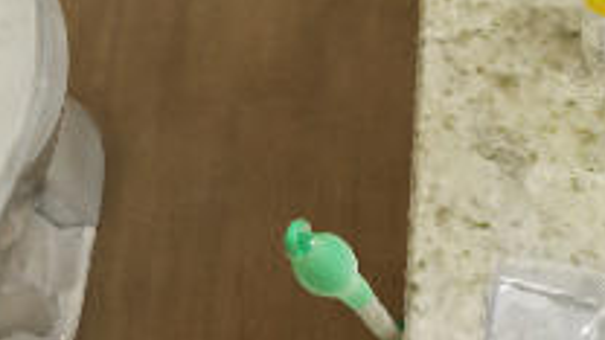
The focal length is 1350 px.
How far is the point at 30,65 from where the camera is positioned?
1631mm

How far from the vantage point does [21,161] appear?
162.2 cm

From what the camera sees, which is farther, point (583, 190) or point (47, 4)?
point (47, 4)

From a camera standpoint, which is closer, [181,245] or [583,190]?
[583,190]

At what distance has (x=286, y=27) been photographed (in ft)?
6.813

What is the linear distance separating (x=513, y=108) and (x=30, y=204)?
0.934 metres

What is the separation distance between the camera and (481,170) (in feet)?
3.428

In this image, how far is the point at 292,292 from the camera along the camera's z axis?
1916 mm

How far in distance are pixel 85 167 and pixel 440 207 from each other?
1032 mm

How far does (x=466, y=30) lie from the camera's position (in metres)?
1.092

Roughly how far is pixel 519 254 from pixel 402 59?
1034mm

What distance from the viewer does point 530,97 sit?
3.479 ft

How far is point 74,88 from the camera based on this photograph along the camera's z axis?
82.73 inches

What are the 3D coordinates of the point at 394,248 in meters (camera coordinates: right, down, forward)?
(0.130, 0.111, 1.913)

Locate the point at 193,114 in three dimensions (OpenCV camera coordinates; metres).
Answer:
(-0.160, -0.082, 2.049)

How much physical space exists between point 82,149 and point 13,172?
37.0cm
